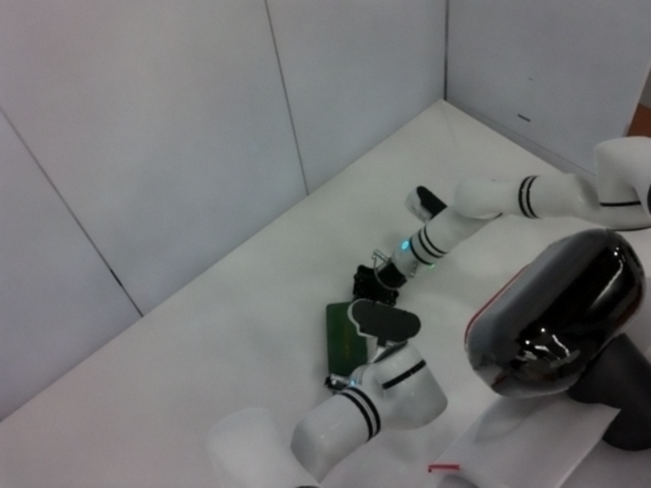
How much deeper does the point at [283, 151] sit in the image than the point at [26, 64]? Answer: The depth of the point at [283, 151] exceeds that of the point at [26, 64] by 42.2 cm.
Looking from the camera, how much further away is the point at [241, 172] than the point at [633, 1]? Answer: Behind the point at [633, 1], at a greater camera distance, sits the point at [241, 172], by 16.8 cm.
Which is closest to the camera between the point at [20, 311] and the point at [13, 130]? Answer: Of the point at [13, 130] and the point at [20, 311], the one nearer the lens is the point at [13, 130].
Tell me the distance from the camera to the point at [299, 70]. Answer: The camera is separated from the point at [299, 70] by 114.4 cm.
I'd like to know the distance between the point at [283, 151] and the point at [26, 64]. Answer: The direct distance between the point at [283, 151] and the point at [26, 64] works out to 51.3 cm.
